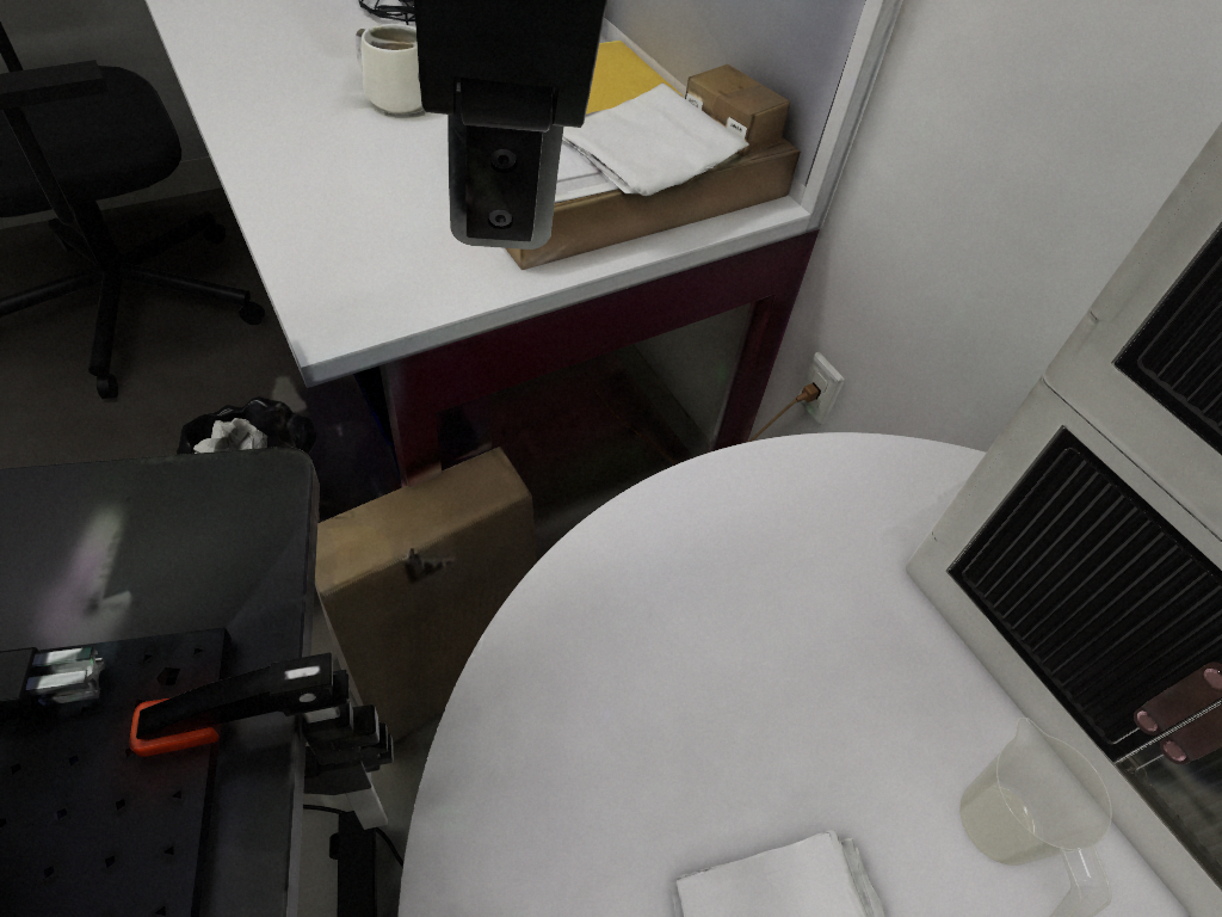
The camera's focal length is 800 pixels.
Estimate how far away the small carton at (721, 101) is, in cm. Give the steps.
Real size: about 15.7 cm
Edges: (687, 81), (781, 138)
Size in the image = sqrt((781 - 687)^2 + (138 - 81)^2) = 110 px
Depth = focal length * real size / size in the image = 800 * 15.7 / 110 = 114.2 cm
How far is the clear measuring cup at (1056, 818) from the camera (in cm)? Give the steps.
Real size: about 9.7 cm
Edges: (1012, 865), (1098, 774)
Size in the image = sqrt((1098 - 1012)^2 + (865 - 774)^2) = 125 px
Depth = focal length * real size / size in the image = 800 * 9.7 / 125 = 62.1 cm
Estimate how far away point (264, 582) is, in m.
0.48
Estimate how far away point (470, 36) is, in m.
0.11
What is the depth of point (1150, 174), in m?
0.79
